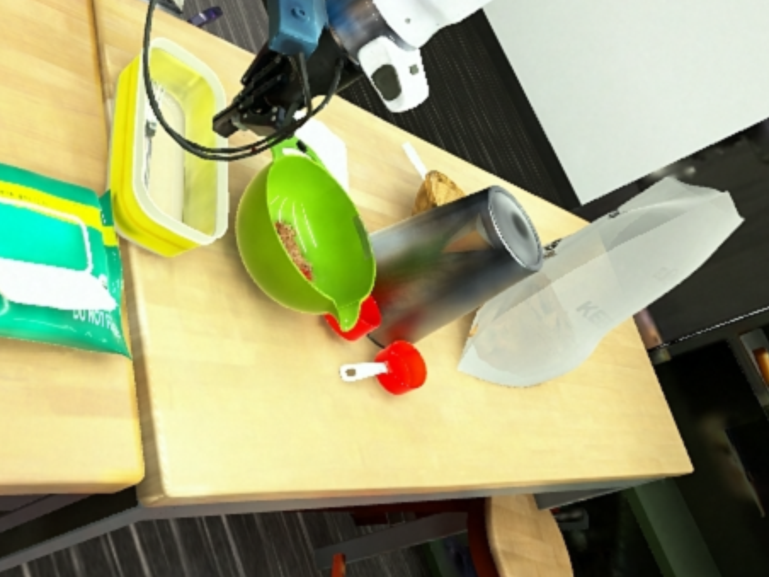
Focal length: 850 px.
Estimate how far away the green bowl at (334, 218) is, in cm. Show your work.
True size ≈ 18.6 cm
Edge pixels: (253, 178), (360, 309)
Apparent size = √((360 − 253)² + (309 − 178)²) = 169 px
Distance from the camera = focal length × true size / apparent size = 850 × 18.6 / 169 = 93.6 cm
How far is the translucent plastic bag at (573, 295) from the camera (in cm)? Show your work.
True size ≈ 41.5 cm
Edge pixels: (475, 376), (705, 187)
Apparent size = √((705 − 475)² + (376 − 187)²) = 298 px
Distance from the camera = focal length × true size / apparent size = 850 × 41.5 / 298 = 118.4 cm
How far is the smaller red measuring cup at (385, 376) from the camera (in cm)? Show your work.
True size ≈ 5.0 cm
Edge pixels: (376, 356), (394, 394)
Apparent size = √((394 − 376)² + (394 − 356)²) = 42 px
Distance from the camera = focal length × true size / apparent size = 850 × 5.0 / 42 = 101.2 cm
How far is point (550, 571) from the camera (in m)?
1.772
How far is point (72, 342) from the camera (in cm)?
69.9
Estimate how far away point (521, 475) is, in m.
1.210
